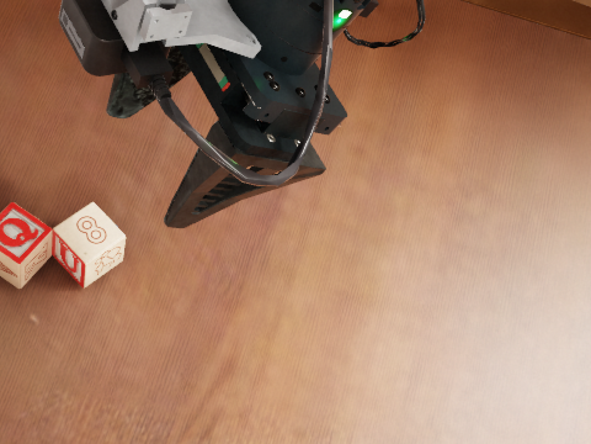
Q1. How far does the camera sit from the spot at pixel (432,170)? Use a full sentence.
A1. Seen from the camera, the spot at pixel (432,170) lies at a depth of 829 millimetres.

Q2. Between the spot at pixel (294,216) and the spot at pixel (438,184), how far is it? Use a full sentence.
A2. The distance from the spot at pixel (438,184) to the spot at pixel (294,216) is 99 millimetres.

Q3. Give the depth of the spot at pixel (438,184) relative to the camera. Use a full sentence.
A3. The camera is separated from the spot at pixel (438,184) by 824 millimetres.

